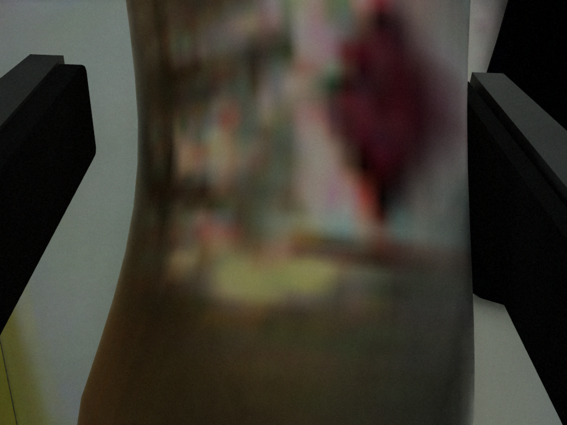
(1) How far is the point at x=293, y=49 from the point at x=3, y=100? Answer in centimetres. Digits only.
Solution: 3
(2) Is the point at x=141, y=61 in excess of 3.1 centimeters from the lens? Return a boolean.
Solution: True
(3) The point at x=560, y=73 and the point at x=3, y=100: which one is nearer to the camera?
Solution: point at x=3, y=100
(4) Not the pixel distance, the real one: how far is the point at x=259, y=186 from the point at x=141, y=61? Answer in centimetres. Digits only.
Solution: 3
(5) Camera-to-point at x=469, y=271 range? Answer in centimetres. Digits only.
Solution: 6
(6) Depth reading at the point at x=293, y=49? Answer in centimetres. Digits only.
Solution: 5
